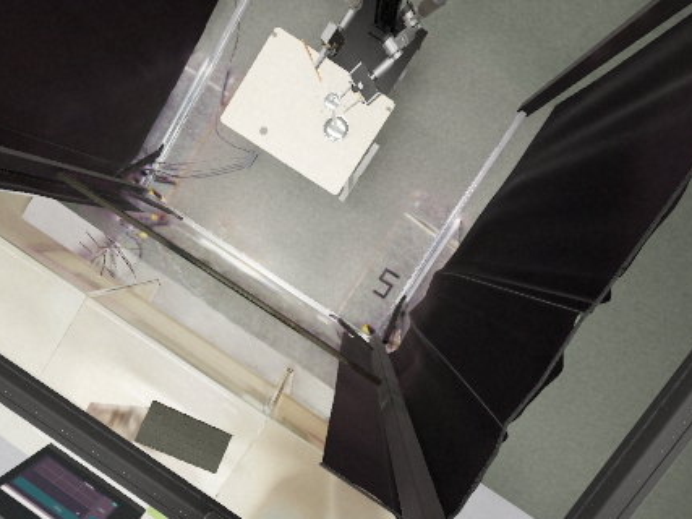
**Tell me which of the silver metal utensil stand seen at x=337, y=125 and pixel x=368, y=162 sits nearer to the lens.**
silver metal utensil stand seen at x=337, y=125

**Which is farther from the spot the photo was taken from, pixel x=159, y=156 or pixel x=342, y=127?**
pixel x=159, y=156

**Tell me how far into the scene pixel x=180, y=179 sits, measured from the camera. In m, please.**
2.62

